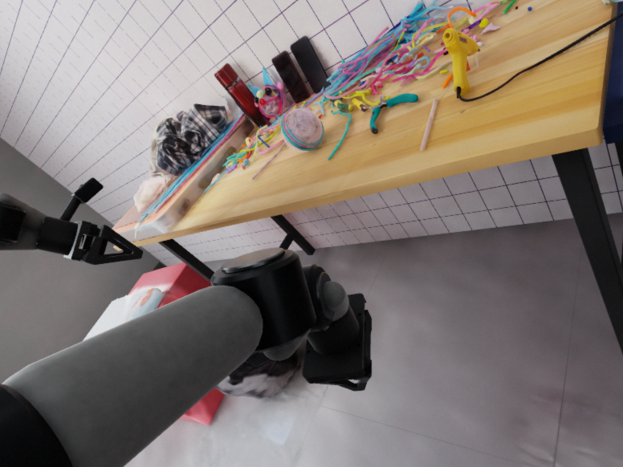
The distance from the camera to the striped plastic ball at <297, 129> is 91.0 cm.
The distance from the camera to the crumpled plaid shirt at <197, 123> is 142.8 cm.
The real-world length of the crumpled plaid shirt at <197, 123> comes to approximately 31.4 cm.
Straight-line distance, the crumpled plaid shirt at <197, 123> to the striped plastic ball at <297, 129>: 70.7 cm.
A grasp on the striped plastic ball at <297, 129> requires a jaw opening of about 10.9 cm.
